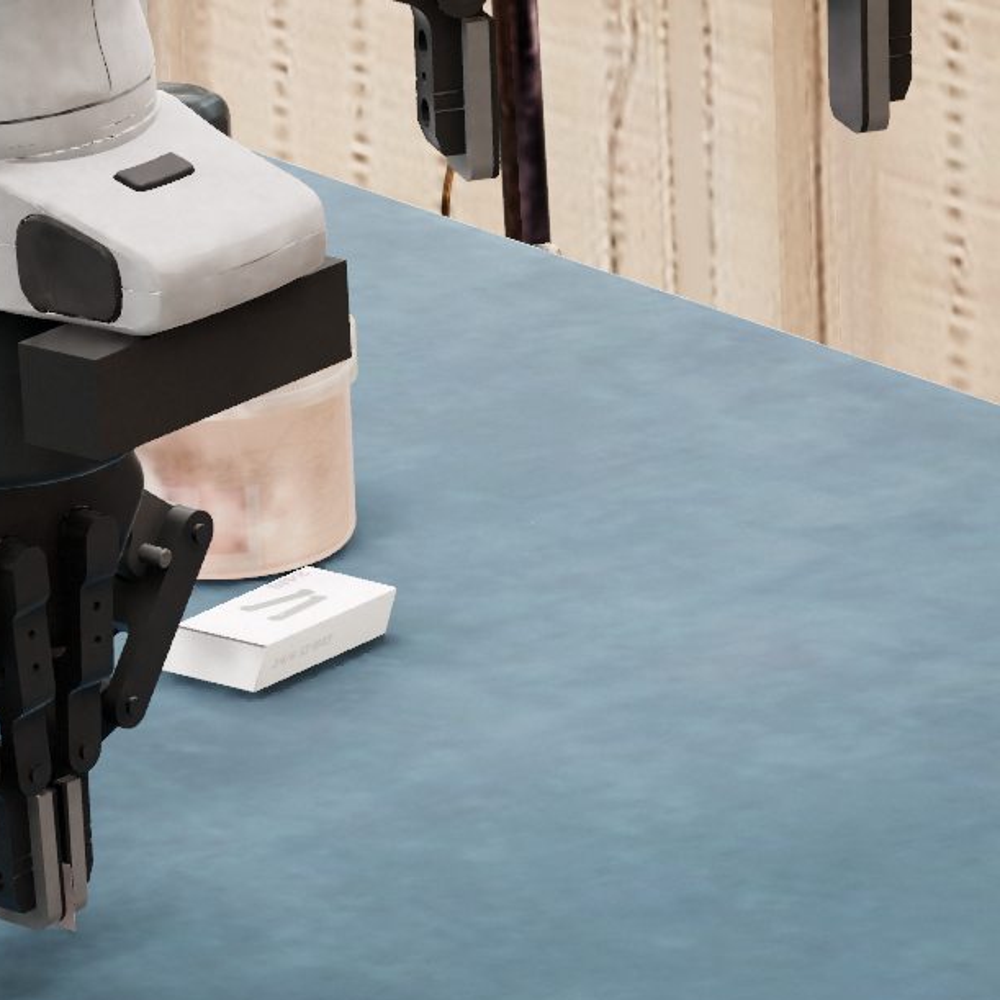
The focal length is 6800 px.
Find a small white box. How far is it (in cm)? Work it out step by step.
Pixel: (213, 650)
Opposite edges: (180, 674), (381, 584)
Size in pixels = √((381 − 180)² + (674 − 584)²) = 220 px
Real size ≈ 6.5 cm
Depth = focal length × real size / size in pixels = 6800 × 6.5 / 220 = 200.9 cm
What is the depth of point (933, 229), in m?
2.87
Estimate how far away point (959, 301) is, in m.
2.87
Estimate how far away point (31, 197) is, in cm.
160.4
